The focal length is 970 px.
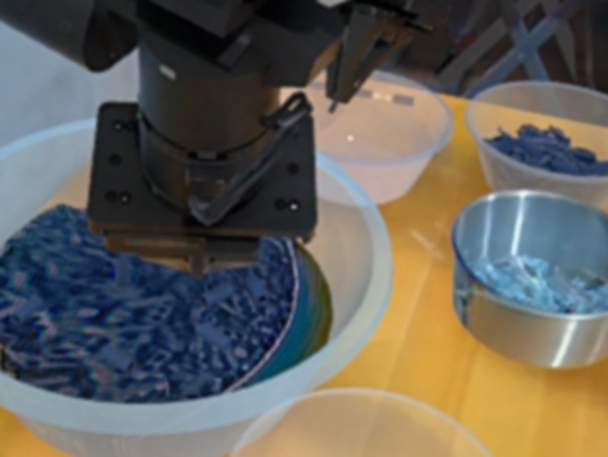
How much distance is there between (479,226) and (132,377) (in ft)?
0.913

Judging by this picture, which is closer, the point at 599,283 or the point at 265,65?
the point at 265,65

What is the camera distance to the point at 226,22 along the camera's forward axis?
1.009 ft

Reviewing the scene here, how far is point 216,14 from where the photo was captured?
0.308 m

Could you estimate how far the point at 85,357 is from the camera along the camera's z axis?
562 mm

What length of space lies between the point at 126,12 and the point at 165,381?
262 millimetres

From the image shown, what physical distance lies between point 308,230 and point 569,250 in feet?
1.107

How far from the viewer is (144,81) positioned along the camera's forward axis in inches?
14.17

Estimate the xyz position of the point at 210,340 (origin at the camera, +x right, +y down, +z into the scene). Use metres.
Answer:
(-0.054, 0.063, 0.559)

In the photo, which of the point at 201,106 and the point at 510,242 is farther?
the point at 510,242

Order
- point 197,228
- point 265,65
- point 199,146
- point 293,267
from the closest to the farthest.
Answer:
point 265,65 < point 199,146 < point 197,228 < point 293,267

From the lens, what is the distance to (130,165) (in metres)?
0.433

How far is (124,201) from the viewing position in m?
0.423

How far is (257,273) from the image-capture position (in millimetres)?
621

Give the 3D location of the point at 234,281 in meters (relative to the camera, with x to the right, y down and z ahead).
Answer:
(-0.044, 0.032, 0.603)

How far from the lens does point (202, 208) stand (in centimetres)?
36.7

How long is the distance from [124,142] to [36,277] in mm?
203

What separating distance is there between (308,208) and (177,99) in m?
0.105

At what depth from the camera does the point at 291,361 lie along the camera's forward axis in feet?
1.866

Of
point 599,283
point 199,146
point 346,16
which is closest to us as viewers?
point 199,146

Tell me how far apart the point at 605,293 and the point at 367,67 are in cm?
24.5

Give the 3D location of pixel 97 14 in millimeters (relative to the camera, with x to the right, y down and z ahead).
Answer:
(-77, -79, 350)
